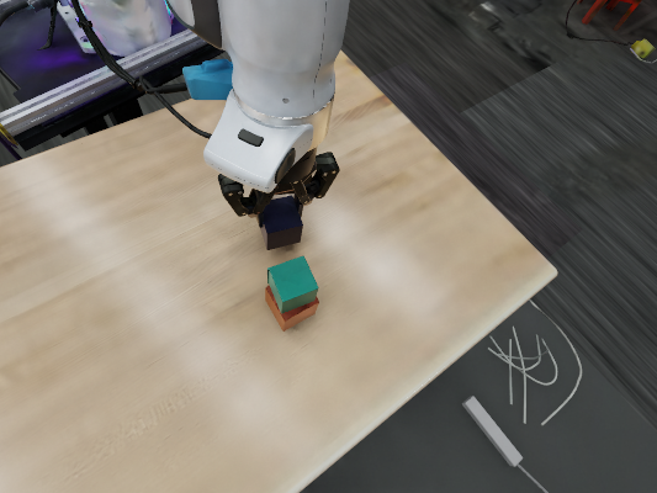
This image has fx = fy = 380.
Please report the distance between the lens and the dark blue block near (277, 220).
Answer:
Along the camera's viewing axis, the dark blue block near (277, 220) is 49.5 centimeters out.
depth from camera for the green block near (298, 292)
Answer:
The green block near (298, 292) appears at a camera distance of 42.0 centimeters.
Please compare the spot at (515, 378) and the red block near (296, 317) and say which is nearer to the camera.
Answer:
In this photo, of the spot at (515, 378) and the red block near (296, 317), the one closer to the camera is the red block near (296, 317).
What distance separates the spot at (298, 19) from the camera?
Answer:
The spot at (298, 19) is at a depth of 23.3 centimeters.
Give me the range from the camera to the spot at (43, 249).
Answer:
The range from the camera to the spot at (43, 249) is 49.6 centimeters.
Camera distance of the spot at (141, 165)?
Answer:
The distance from the camera to the spot at (141, 165) is 57.6 centimeters.
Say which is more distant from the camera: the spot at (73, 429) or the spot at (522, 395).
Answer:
Of the spot at (73, 429) and the spot at (522, 395), the one with the larger depth is the spot at (522, 395).
